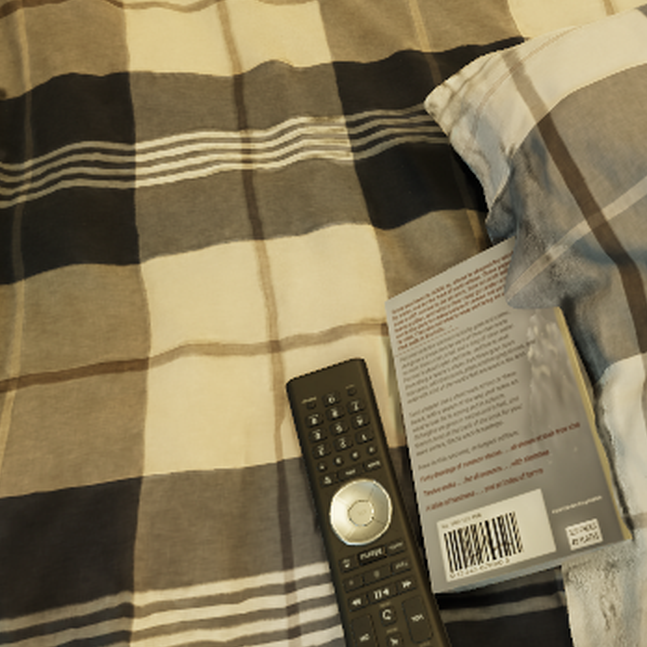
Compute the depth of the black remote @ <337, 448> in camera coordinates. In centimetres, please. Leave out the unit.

36.8

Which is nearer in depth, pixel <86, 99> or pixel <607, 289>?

pixel <607, 289>

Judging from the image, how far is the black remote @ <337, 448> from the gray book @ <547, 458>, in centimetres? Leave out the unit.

12.1

